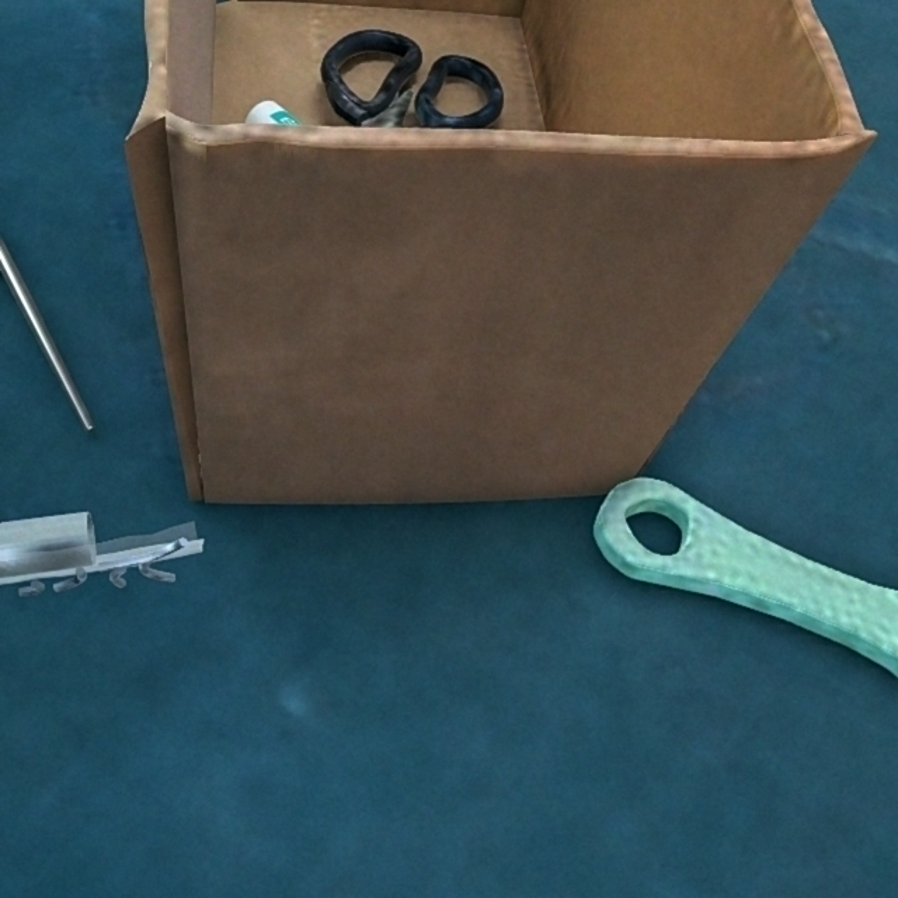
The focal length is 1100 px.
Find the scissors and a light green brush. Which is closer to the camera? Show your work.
Scissors: pixel (389, 108), depth: about 37.6 cm
Light green brush: pixel (756, 577), depth: about 29.7 cm
Comparison: 29.7 < 37.6
Closer: light green brush
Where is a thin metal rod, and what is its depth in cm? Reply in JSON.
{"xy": [58, 368], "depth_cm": 31.7}
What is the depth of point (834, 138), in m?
0.21
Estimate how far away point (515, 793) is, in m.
0.27
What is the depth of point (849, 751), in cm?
28.1
